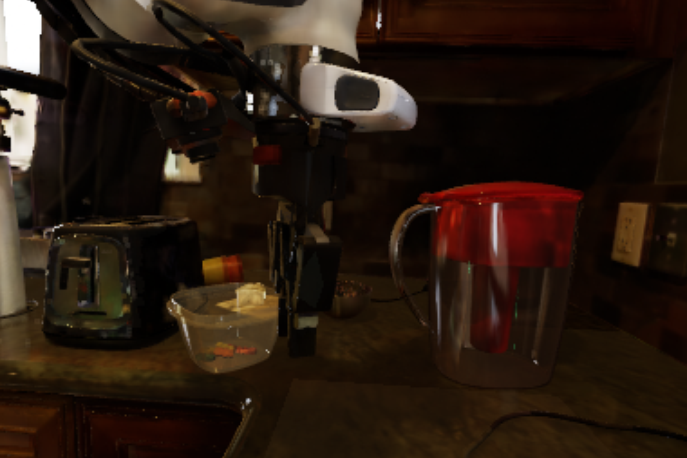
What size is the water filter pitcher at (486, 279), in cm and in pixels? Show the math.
Physical size ≈ 24.5 cm
Edge pixels: (486, 199), (486, 389)
Size in the image = 389 - 199 = 190 px
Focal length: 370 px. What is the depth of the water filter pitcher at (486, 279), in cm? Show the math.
Distance = focal length * physical size / size in the image = 370 * 24.5 / 190 = 47.7 cm
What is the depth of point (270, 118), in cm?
26.2
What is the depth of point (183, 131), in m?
0.198
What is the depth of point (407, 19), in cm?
62.7
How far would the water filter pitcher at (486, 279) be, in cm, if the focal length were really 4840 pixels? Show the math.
Distance = focal length * physical size / size in the image = 4840 * 24.5 / 190 = 624.1 cm
